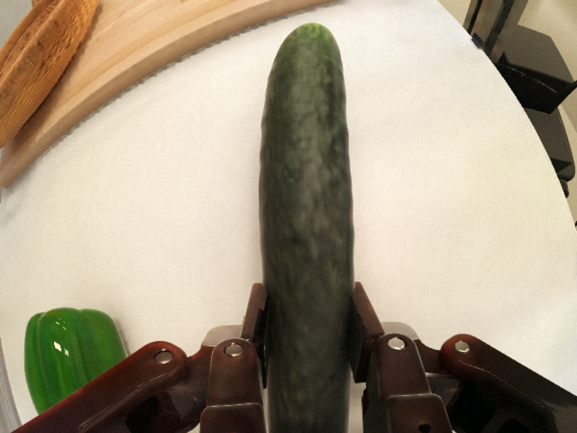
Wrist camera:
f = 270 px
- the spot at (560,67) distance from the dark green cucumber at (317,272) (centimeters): 86.4
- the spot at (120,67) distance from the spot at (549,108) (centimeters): 96.4
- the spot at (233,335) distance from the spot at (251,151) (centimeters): 11.9
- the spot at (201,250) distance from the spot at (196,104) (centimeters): 11.0
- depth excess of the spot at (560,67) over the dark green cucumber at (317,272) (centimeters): 29.2
